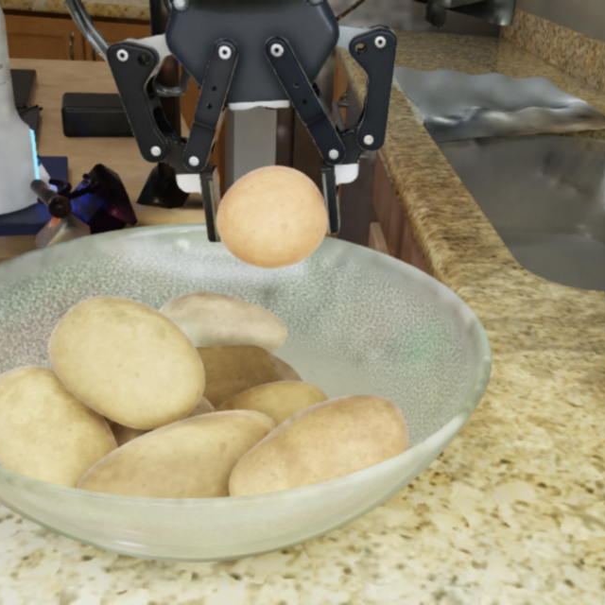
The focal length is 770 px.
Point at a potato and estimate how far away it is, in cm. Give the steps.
Position in the image: (136, 354)
Opposite edges: (95, 411), (161, 312)
Apparent span = sqrt((161 - 95)**2 + (411 - 312)**2) = 119 px
True span ~ 5.4 cm
Distance = focal length * true span / apparent span = 770 * 5.4 / 119 = 34.9 cm
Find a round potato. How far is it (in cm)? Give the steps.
Position in the image: (284, 225)
Opposite edges: (223, 242), (321, 193)
Apparent span = sqrt((321 - 223)**2 + (242 - 193)**2) = 110 px
True span ~ 5.7 cm
Distance = focal length * true span / apparent span = 770 * 5.7 / 110 = 39.9 cm
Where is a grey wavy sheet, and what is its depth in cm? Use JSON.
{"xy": [468, 114], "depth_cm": 138.8}
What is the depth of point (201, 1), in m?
0.36
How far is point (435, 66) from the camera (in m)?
1.92
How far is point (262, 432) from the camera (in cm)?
36.3
